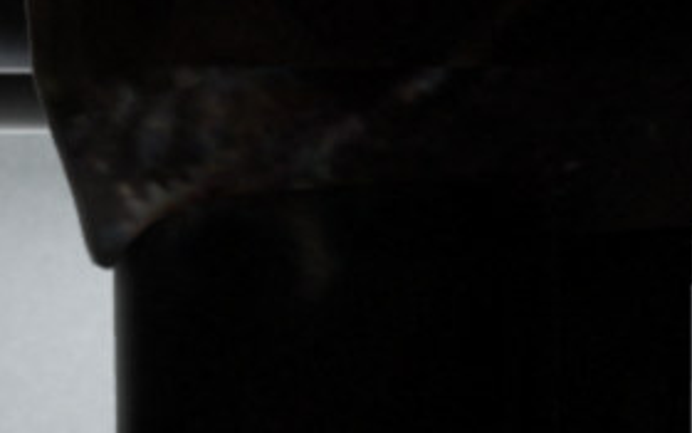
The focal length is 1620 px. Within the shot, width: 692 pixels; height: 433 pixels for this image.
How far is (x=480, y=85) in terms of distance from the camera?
94mm

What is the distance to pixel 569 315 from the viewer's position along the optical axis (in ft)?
0.418

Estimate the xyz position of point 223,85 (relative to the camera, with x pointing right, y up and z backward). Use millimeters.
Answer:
(-7, 7, -93)

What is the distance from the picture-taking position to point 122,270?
0.106m

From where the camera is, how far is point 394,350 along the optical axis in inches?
3.93

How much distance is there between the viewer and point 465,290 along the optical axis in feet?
0.329

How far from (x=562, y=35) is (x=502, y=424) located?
1.01 inches

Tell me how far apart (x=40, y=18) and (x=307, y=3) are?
0.048ft

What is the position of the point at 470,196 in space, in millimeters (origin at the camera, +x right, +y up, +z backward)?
(8, 1, -101)

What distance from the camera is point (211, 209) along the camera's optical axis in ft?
0.332

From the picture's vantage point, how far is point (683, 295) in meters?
0.128

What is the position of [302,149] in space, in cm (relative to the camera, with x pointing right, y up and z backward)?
(-0.3, 0.4, -9.8)

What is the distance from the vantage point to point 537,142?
9.8cm

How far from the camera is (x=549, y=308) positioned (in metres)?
0.106
